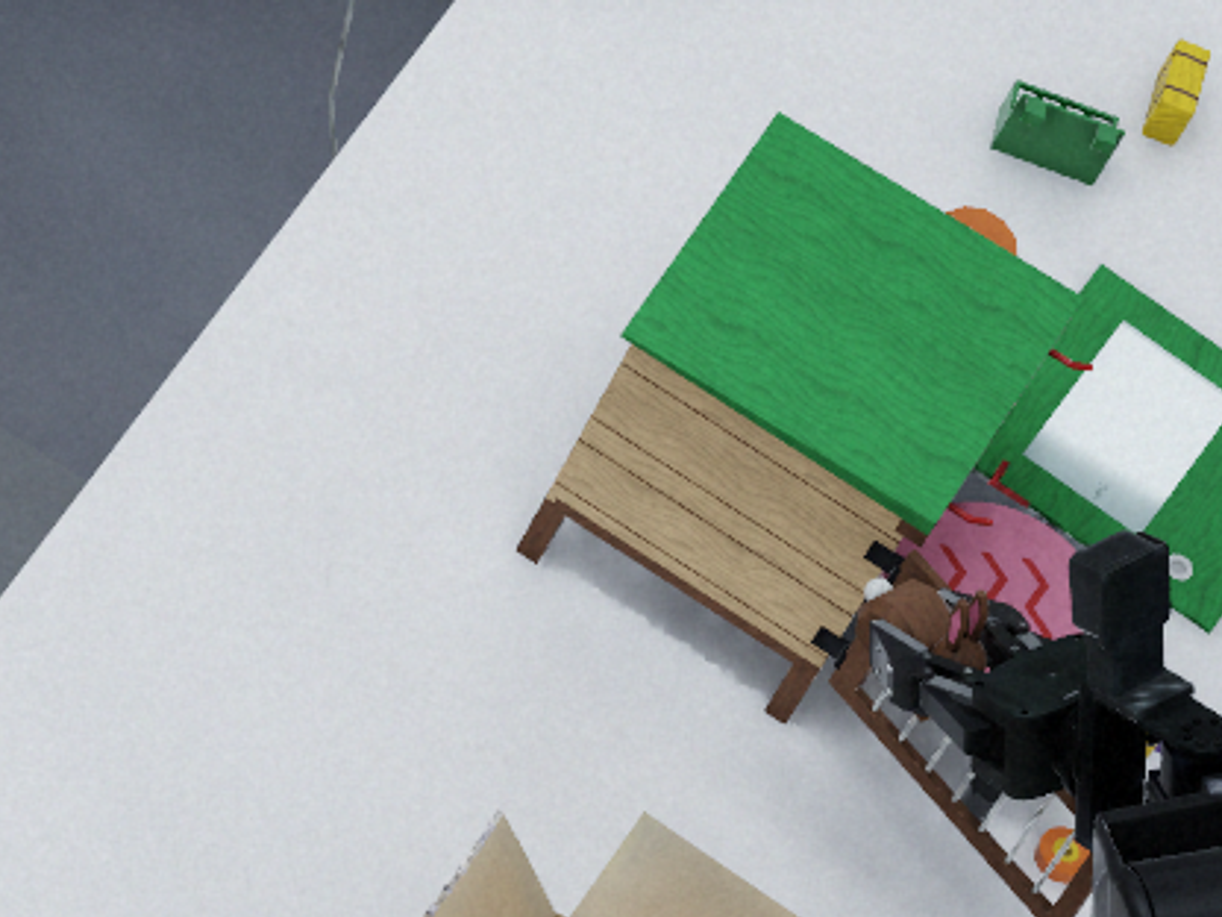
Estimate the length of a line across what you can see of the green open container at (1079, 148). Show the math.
Real span: about 7.2 cm
Edge pixels: (999, 112), (1113, 155)
Span in the image = sqrt((1113 - 999)^2 + (155 - 112)^2) = 122 px
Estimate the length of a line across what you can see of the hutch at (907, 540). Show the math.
Real span: about 28.5 cm
Edge pixels: (778, 721), (1081, 297)
Span in the image = sqrt((1081 - 778)^2 + (721 - 297)^2) = 521 px
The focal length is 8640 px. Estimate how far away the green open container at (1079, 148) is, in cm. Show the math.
Depth = focal length * real span / span in the image = 8640 * 7.2 / 122 = 509.9 cm
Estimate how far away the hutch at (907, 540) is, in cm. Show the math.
Depth = focal length * real span / span in the image = 8640 * 28.5 / 521 = 472.6 cm
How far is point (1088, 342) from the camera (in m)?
4.91
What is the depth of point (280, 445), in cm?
468.8
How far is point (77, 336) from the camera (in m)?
5.67
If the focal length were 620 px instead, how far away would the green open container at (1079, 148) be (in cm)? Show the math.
Depth = focal length * real span / span in the image = 620 * 7.2 / 122 = 36.6 cm
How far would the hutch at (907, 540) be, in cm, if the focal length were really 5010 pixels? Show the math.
Depth = focal length * real span / span in the image = 5010 * 28.5 / 521 = 274.1 cm
